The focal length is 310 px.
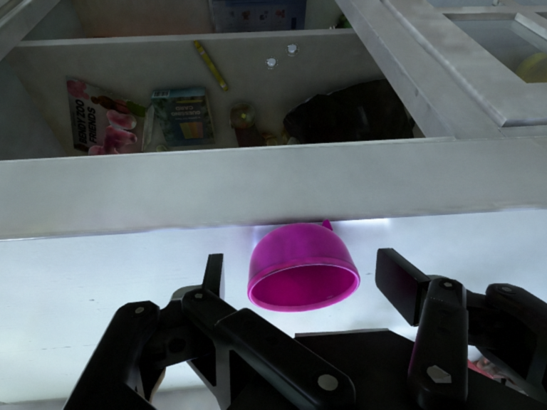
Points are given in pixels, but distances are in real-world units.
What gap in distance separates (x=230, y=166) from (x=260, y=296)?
0.083 meters

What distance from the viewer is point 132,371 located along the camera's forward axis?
0.257 feet

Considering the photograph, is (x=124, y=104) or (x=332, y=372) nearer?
(x=332, y=372)

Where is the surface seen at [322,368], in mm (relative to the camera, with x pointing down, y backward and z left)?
(38, -73, -11)

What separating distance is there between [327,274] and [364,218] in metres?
0.040

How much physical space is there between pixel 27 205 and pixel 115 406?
0.518 feet

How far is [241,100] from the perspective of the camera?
541mm

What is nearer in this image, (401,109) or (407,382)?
(407,382)

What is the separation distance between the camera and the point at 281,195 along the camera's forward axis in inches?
7.25

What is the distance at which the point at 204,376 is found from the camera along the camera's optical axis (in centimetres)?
10.4

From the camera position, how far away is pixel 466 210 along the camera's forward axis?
0.600 ft

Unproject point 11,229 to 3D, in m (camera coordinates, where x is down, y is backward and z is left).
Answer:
(0.013, -0.162, 0.142)

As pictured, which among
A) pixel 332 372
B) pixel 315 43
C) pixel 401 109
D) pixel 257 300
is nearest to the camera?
pixel 332 372

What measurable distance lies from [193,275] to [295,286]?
0.070 metres

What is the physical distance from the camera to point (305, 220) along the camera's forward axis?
174 mm

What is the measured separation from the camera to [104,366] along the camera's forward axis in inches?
3.04

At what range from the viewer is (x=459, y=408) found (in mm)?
68
